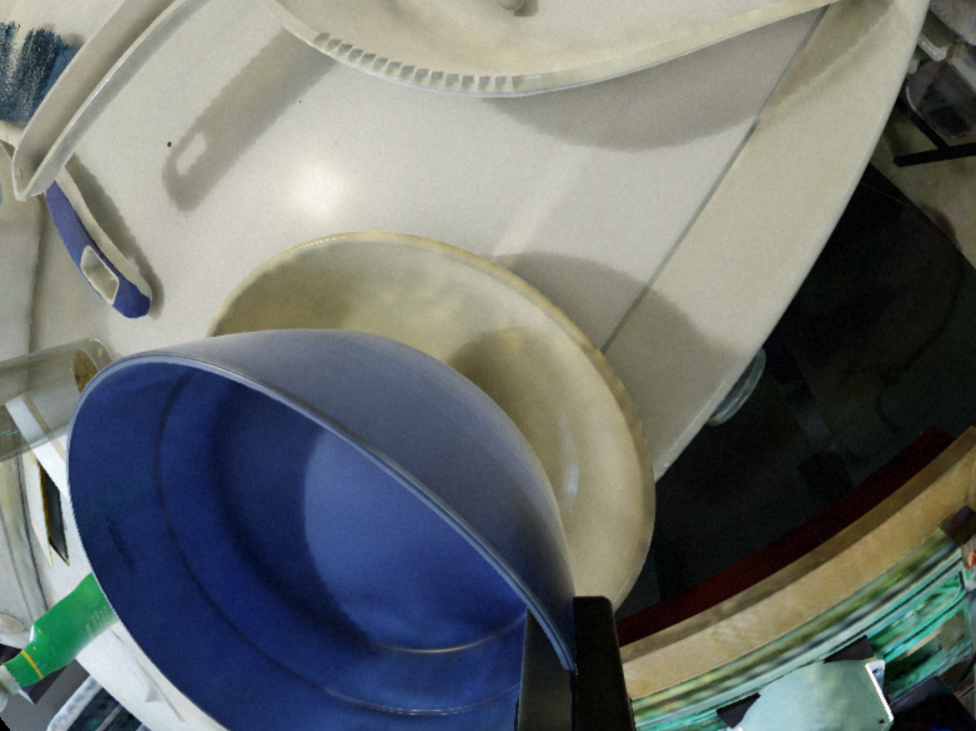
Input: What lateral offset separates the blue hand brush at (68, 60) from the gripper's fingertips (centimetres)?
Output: Estimate: 27.7 centimeters to the left.
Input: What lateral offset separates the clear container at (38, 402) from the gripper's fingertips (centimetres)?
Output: Estimate: 23.8 centimeters to the left.
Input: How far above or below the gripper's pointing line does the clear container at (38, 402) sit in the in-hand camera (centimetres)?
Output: I'd say 0.4 centimeters up.
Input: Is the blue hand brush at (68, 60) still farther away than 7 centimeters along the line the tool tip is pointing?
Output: yes
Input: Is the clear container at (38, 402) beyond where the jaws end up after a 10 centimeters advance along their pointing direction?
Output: no
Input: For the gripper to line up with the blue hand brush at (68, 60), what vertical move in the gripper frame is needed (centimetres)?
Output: Looks like 18.3 centimeters up.
